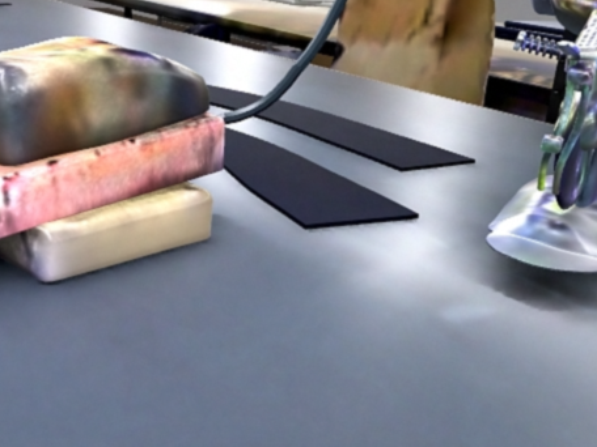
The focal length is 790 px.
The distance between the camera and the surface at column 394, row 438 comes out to 25.3 cm.
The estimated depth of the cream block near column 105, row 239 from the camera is 34.4 cm.
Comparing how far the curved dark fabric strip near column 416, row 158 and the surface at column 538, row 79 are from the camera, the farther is the surface at column 538, row 79.
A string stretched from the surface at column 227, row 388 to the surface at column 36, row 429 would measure 6.4 cm.
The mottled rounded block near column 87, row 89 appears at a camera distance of 33.2 cm.
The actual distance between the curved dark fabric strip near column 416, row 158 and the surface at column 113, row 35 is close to 65.2 cm.
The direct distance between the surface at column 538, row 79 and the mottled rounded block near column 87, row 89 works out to 159.5 cm.
